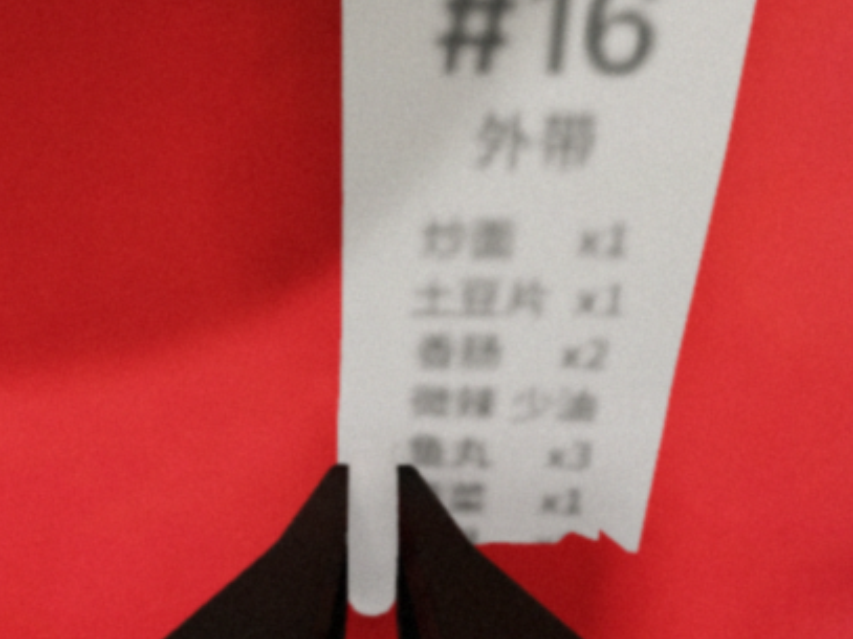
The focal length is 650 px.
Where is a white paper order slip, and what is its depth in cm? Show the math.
Location: (497, 101)
Edges: (344, 207), (712, 209)
Size in the image = sqrt((712 - 344)^2 + (209 - 207)^2) = 368 px
Real size ≈ 5.6 cm
Distance = focal length * real size / size in the image = 650 * 5.6 / 368 = 9.9 cm
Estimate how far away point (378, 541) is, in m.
0.11
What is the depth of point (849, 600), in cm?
12.7
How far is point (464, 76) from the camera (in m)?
0.09
